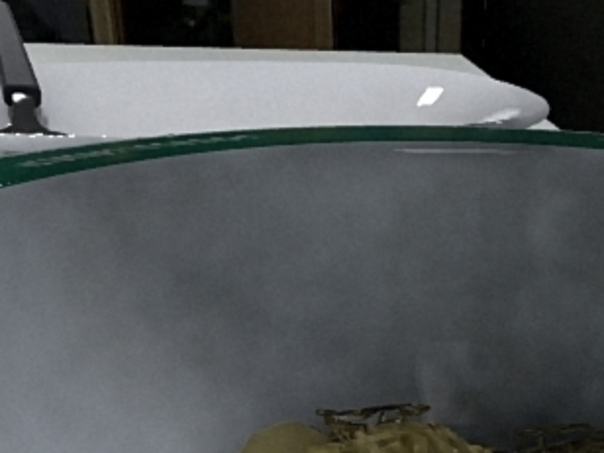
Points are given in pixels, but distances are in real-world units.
> how far away is pixel <34, 308> from pixel <28, 434>
1.6 centimetres.
> How far is pixel <479, 140> to pixel <571, 291>?
3.1 centimetres.
> What's the distance from my viewpoint to pixel <34, 308>?
10.2 centimetres.
> So how far away from us is pixel <501, 332> in this picture?
12.6 centimetres.
> Find the depth of pixel <479, 140>.
13.5 centimetres.
